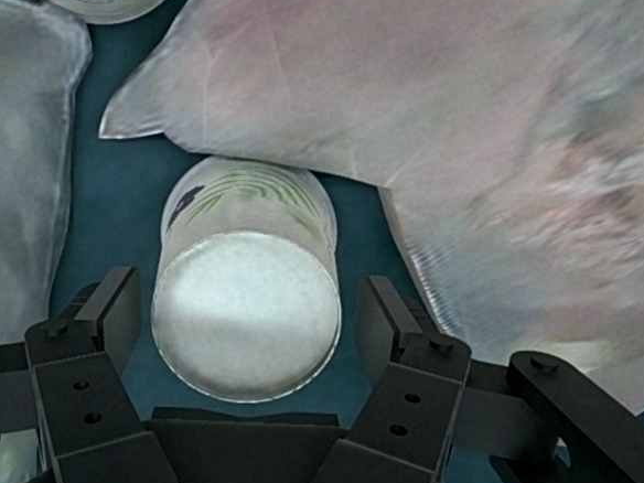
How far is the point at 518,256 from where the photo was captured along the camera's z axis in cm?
20.3

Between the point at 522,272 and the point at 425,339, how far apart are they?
0.105 metres

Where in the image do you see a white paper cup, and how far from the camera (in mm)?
[251,238], 139 mm

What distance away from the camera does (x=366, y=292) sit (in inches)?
5.73

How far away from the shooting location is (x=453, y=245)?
20.4 cm

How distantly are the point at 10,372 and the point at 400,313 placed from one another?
0.086 m

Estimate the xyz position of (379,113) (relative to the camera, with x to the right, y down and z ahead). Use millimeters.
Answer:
(18, -42, 179)

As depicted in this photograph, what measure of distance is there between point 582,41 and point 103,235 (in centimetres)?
18.1

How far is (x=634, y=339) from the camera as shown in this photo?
0.219 metres

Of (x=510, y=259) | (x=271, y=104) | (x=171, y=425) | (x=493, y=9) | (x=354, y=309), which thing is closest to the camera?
(x=171, y=425)

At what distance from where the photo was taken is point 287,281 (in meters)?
0.144

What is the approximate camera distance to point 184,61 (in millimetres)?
178

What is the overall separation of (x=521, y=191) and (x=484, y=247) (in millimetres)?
24

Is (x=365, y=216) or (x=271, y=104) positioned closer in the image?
(x=271, y=104)

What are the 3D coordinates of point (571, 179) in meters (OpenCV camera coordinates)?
(0.080, -0.020, 0.187)

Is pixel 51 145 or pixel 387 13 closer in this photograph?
pixel 387 13

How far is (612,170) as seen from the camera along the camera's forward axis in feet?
0.604

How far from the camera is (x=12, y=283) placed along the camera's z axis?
0.181m
